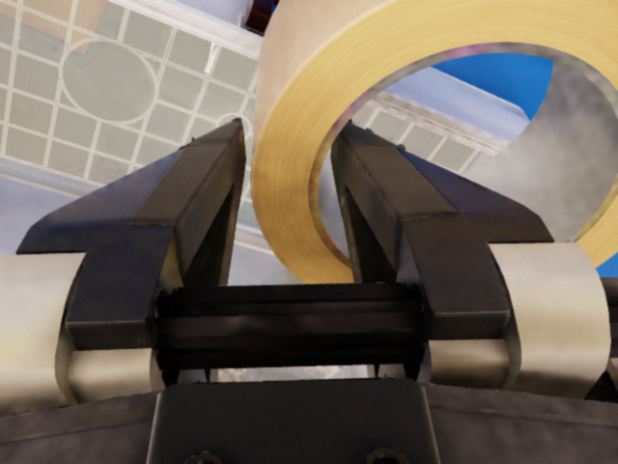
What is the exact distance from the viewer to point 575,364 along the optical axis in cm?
7.6

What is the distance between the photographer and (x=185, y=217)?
0.308 feet

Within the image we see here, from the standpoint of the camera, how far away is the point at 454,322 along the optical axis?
0.078m

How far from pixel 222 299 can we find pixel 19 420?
0.034 m

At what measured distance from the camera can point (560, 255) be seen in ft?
0.278

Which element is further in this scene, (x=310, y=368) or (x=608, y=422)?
(x=310, y=368)

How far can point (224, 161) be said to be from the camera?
0.129 meters

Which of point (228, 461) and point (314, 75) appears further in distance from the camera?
point (314, 75)

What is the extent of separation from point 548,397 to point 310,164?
84 mm

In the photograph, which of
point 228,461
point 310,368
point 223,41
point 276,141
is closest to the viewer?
point 228,461

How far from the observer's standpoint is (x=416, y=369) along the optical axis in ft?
0.314

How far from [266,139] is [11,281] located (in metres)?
0.068

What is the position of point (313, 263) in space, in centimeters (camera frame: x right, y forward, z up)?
(0.1, 16.3, -0.9)

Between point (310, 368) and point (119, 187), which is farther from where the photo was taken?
point (310, 368)

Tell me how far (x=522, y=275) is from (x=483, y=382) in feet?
0.055

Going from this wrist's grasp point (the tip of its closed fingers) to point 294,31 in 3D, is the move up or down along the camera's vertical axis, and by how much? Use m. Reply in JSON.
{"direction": "up", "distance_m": 0.018}

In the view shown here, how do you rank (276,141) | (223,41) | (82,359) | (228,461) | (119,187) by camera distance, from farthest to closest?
(223,41)
(276,141)
(119,187)
(82,359)
(228,461)

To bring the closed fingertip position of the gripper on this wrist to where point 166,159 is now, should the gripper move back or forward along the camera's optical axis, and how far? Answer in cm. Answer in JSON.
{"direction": "back", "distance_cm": 3.9}

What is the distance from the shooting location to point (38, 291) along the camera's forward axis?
7.9 cm

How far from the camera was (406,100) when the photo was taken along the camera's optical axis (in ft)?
0.775

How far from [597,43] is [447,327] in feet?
0.252

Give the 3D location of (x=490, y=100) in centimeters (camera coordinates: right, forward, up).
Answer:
(9.8, 30.2, 7.1)

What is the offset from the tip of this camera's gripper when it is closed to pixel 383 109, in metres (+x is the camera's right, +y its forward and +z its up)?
(0.037, 0.072, 0.022)

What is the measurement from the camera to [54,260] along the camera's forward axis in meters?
0.084

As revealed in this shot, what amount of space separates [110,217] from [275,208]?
6.1 cm

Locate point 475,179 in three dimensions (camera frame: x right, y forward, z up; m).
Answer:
(0.059, 0.198, 0.019)

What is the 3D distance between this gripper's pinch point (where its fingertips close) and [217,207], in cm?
4.8
